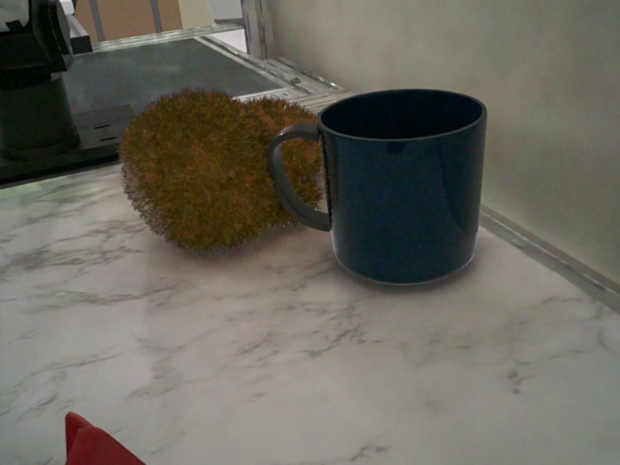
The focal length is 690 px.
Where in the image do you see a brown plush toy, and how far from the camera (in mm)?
[197,165], 384 mm

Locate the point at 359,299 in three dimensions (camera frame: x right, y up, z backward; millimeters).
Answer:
(26, -36, -365)

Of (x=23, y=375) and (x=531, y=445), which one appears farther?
(x=23, y=375)

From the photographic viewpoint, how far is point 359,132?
0.409 m

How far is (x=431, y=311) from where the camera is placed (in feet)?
1.147

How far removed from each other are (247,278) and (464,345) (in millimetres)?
133

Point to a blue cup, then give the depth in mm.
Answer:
(379, 168), 336 mm

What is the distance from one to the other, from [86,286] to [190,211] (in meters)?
0.077

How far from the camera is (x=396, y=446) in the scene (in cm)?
26.9

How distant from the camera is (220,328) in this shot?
0.352m

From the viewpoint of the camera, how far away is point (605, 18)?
386 millimetres

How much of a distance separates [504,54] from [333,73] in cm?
30.8

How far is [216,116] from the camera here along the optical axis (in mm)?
393

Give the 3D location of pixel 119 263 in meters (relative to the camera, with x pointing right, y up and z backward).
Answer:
(-0.118, -0.019, -0.425)

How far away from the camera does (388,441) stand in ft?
0.892

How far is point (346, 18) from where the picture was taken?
0.691 meters

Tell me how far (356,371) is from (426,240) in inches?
3.23

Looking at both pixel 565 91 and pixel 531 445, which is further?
pixel 565 91

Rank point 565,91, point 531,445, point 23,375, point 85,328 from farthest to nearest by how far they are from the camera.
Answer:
point 565,91 > point 85,328 > point 23,375 > point 531,445
